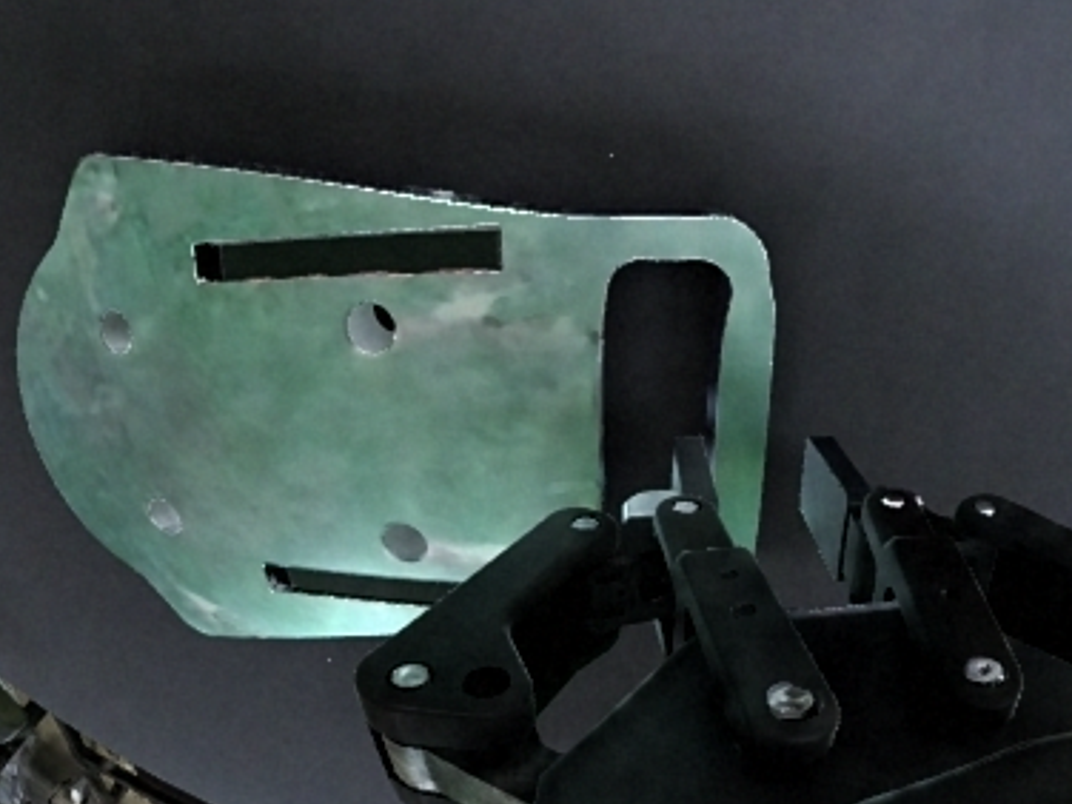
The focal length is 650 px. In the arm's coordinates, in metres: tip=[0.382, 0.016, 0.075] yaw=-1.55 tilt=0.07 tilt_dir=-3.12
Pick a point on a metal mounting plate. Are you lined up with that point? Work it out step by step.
Metal mounting plate: pixel (181, 295)
Where the gripper would land: (741, 446)
Gap right in the image: about -0.169 m
Gap up in the image: about 0.048 m
Image right, in the arm's axes = (cos(yaw), sin(yaw)) = (cos(-1.55), sin(-1.55)) = (0.021, -1.000)
Image up, in the arm's axes = (-sin(yaw), cos(yaw)) = (1.000, 0.021)
Move = gap right * image right + gap up * image up = -0.169 * (0.021, -1.000) + 0.048 * (1.000, 0.021) = (0.044, 0.170) m
Target = tip + move = (0.382, 0.016) + (0.044, 0.170) = (0.426, 0.186) m
Distance to move = sqrt(0.044^2 + 0.170^2) = 0.176 m
Lined up (within 0.02 m)? 0.176 >= 0.02, so no
